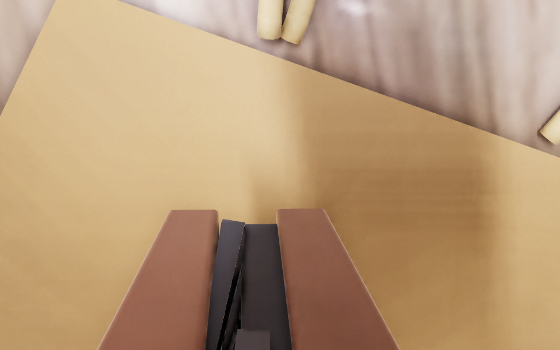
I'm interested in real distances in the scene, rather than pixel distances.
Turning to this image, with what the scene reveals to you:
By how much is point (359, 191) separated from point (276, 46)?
0.025 metres

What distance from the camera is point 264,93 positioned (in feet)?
0.326

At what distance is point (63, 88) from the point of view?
9.7 cm

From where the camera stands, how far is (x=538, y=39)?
0.104m

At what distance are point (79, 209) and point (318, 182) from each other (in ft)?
0.119

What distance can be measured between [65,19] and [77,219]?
30 mm

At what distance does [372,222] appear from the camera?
10.9 cm

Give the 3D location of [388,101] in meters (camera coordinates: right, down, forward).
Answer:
(0.016, -0.011, 0.101)

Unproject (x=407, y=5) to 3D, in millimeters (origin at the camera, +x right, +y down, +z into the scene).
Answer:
(19, -25, 101)

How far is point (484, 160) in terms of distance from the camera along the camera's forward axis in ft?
0.347

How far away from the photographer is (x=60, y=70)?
0.096 m

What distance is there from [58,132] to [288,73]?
3.4 cm

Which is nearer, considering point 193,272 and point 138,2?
point 193,272

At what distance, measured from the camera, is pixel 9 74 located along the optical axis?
0.329 ft

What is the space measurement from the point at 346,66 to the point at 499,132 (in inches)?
1.08

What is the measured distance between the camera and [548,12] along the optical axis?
10.3cm

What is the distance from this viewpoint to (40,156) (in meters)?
0.101

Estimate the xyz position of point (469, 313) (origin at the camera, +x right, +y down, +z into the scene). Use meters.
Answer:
(0.032, 0.023, 0.117)

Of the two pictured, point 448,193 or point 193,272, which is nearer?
point 193,272

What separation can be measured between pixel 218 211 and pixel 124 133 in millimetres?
18
